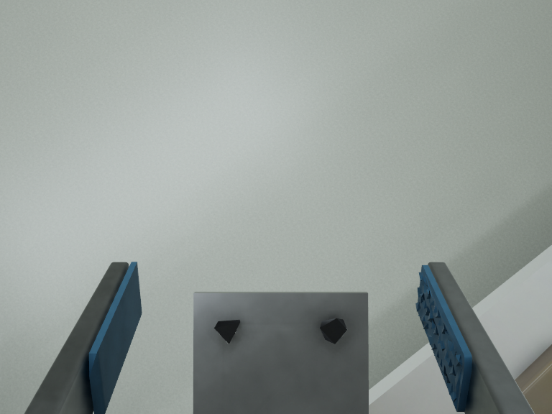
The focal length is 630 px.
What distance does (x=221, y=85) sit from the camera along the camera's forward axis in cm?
133.7

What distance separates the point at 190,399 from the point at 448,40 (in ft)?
3.08

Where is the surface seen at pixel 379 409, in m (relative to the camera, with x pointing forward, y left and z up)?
(0.337, -0.055, -0.108)

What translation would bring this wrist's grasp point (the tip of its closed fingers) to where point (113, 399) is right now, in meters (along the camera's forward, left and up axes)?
(0.956, 0.302, -0.329)

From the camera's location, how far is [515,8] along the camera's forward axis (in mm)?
1448

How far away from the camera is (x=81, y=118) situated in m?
1.29

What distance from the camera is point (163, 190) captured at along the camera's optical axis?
1.27m

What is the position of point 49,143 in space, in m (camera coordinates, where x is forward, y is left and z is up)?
(1.274, 0.454, 0.128)

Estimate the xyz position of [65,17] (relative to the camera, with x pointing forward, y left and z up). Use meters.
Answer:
(1.340, 0.445, 0.401)

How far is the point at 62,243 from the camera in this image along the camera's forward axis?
1.23m

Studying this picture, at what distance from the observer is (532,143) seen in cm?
137.3

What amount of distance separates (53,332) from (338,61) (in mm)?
802

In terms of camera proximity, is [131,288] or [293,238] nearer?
[131,288]

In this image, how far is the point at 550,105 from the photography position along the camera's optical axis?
139.8 centimetres

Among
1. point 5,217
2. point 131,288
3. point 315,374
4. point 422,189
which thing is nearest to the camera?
point 315,374

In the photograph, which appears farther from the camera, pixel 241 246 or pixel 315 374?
pixel 241 246

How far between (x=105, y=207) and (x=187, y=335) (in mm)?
301

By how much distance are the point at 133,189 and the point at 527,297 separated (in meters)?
1.01

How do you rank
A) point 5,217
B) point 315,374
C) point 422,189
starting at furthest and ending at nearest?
point 422,189 > point 5,217 > point 315,374

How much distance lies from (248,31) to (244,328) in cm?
133.6

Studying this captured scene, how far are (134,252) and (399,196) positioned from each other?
1.801 feet

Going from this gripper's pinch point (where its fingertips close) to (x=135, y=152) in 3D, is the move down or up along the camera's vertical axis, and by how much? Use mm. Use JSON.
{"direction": "up", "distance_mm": 139}

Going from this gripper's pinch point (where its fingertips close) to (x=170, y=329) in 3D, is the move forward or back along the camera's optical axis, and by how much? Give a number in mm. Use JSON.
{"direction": "forward", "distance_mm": 995}

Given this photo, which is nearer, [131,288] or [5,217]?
[131,288]

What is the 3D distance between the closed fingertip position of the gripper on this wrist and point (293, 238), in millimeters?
1060

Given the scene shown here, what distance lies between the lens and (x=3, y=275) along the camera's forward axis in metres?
1.21

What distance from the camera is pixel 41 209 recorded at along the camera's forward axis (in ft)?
4.07
